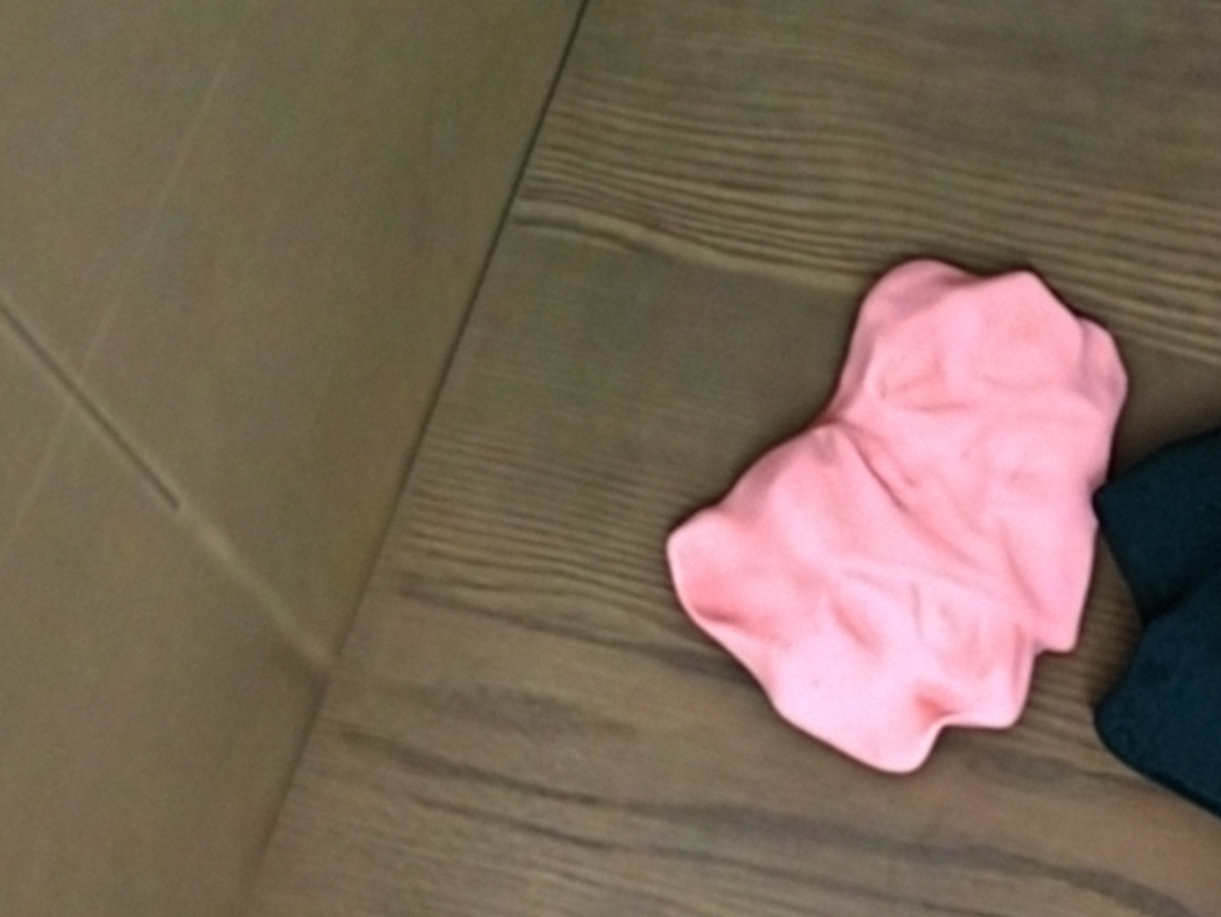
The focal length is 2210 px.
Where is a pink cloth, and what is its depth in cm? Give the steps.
Location: (935, 480)
Endpoints: (776, 709), (1092, 322)
Size in the image = √((1092 - 776)² + (709 - 322)²) = 500 px
Actual size ≈ 21.9 cm
Depth = focal length × actual size / size in the image = 2210 × 21.9 / 500 = 96.8 cm
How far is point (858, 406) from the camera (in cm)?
96.3
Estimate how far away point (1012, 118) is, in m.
1.06
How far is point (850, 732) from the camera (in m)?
0.92
